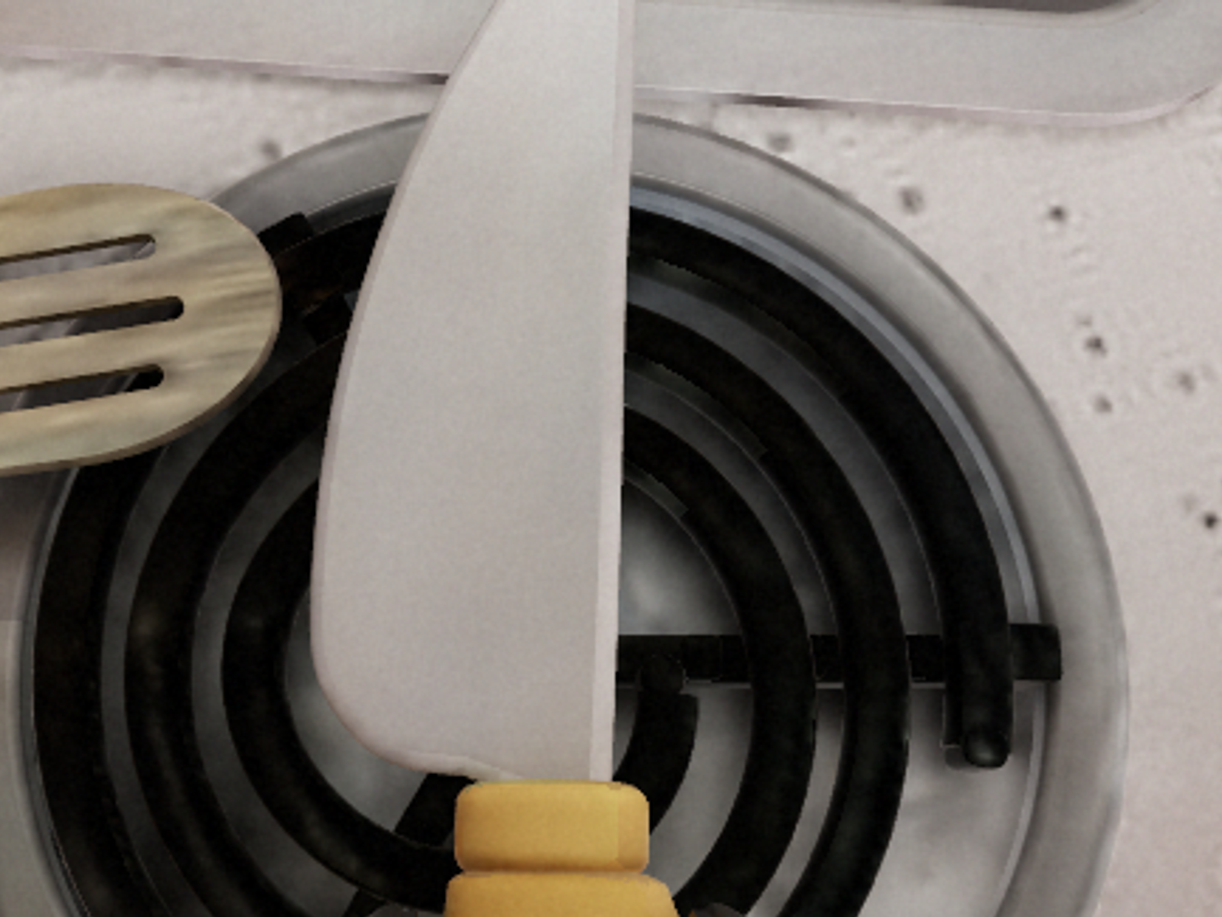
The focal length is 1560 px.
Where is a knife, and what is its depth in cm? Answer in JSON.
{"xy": [436, 365], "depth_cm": 13.0}
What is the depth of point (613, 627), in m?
0.121
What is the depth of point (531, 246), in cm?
13.1
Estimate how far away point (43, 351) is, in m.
0.166
